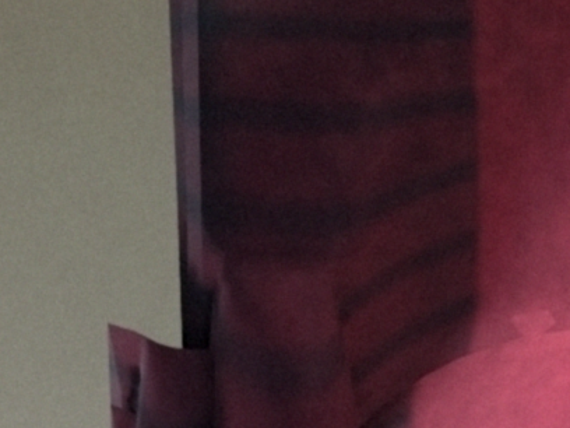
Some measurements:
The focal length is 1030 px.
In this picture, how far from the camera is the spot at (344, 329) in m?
0.093 m, roughly.
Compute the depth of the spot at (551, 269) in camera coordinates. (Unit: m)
0.116 m.
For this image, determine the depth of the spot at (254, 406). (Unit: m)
About 0.081 m.
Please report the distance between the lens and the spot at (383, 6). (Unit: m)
I'd estimate 0.106 m.
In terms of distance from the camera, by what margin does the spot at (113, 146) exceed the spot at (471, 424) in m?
Around 0.202 m, I think.
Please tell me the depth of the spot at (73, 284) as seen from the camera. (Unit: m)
It's 0.317 m away.
